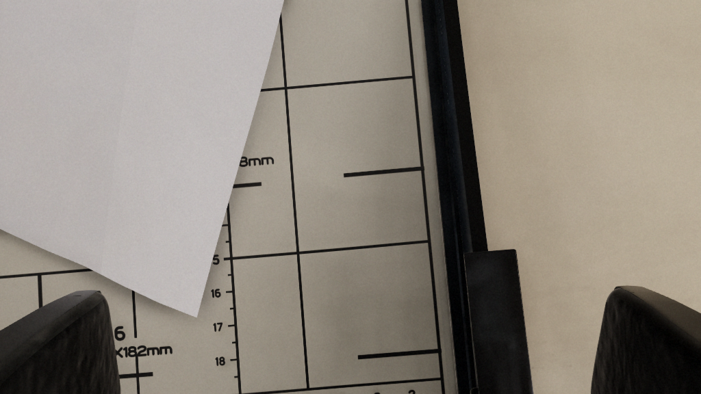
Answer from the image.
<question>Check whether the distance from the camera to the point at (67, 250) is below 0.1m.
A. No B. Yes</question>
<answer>A. No</answer>
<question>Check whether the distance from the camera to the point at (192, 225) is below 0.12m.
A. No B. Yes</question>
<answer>A. No</answer>
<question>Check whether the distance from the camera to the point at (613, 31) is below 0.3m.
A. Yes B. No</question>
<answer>A. Yes</answer>
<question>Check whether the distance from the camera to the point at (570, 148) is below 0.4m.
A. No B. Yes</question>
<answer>B. Yes</answer>
